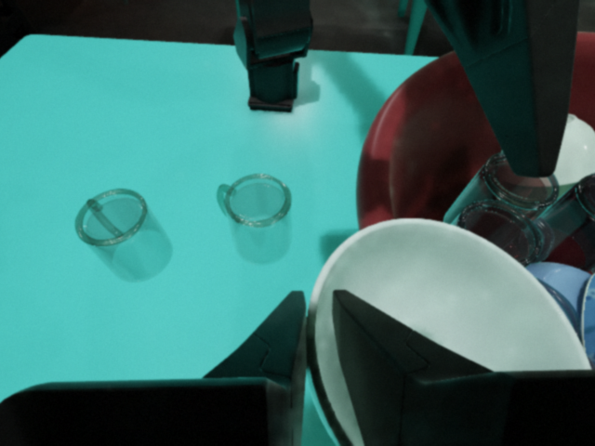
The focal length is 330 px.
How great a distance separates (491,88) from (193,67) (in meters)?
0.55

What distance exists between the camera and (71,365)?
11.09 inches

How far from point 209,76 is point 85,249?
1.095 feet

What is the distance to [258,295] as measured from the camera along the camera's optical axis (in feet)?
1.06

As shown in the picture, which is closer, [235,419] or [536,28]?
[235,419]

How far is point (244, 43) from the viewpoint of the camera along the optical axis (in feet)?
1.25

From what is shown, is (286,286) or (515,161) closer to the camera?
(515,161)

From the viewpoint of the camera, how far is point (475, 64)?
0.315 feet

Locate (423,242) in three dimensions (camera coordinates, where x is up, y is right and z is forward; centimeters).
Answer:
(-0.7, 4.5, 12.2)

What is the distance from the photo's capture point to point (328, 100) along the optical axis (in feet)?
1.63

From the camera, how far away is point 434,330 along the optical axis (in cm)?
13.8

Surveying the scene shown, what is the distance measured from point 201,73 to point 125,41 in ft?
0.61

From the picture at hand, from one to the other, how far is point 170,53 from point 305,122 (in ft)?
0.97

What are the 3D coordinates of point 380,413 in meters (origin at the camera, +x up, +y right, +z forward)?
(-0.038, 0.016, 0.067)

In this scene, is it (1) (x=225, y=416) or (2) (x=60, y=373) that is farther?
(2) (x=60, y=373)

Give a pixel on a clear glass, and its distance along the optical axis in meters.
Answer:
(269, 219), 0.284 meters

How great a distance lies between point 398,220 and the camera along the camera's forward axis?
112mm

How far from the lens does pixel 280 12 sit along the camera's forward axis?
35.6 centimetres
